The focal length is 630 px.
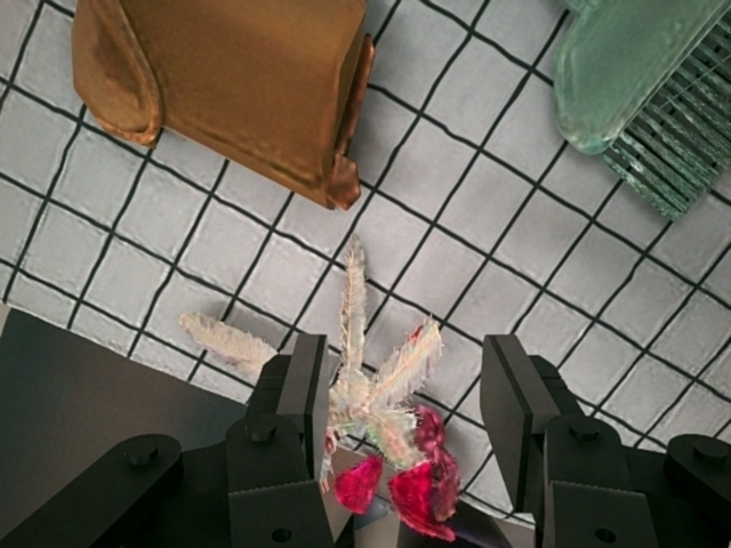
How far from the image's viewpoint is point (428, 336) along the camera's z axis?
0.27m

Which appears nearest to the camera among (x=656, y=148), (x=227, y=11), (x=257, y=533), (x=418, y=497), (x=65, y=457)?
(x=257, y=533)

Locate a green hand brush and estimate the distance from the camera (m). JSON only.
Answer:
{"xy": [607, 74], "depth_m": 0.313}

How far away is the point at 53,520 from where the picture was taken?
0.09 metres

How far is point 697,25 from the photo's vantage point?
0.31m

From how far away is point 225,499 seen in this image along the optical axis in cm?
10.1

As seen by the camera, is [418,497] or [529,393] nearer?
[529,393]

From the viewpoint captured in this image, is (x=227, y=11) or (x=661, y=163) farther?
(x=661, y=163)

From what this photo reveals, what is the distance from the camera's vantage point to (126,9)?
26.2 centimetres

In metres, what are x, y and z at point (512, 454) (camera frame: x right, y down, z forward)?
(0.029, 0.035, 0.122)

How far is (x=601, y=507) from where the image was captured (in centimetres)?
8.2

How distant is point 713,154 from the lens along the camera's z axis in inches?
13.12

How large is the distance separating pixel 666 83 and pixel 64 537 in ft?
1.11

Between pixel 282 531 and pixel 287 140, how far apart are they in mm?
234

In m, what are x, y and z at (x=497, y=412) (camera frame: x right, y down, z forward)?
(0.028, 0.030, 0.135)

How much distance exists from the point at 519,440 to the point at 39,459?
0.71 meters

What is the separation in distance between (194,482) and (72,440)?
2.173 feet

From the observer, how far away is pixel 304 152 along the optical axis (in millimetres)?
294
